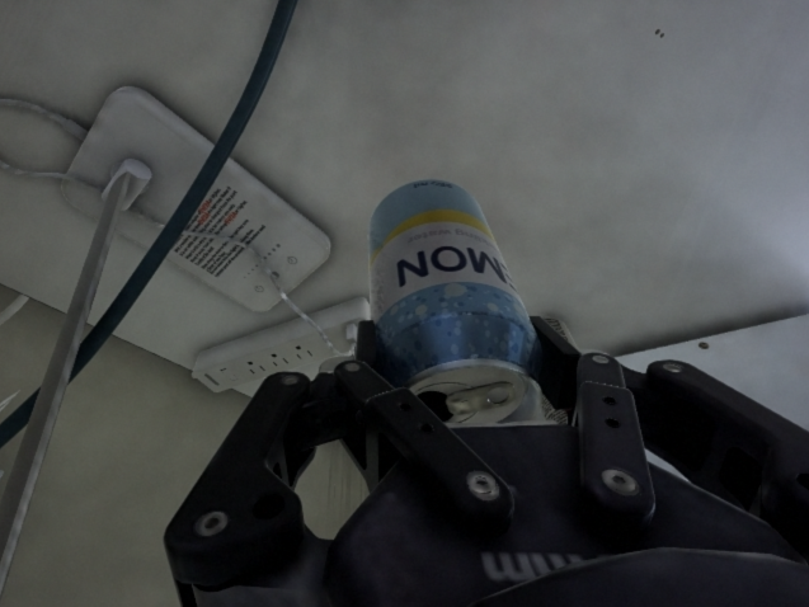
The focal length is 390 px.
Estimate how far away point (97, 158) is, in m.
0.273
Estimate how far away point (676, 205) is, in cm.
33.6
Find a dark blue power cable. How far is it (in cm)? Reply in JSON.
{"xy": [106, 330], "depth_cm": 21.4}
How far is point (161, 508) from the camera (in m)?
0.370
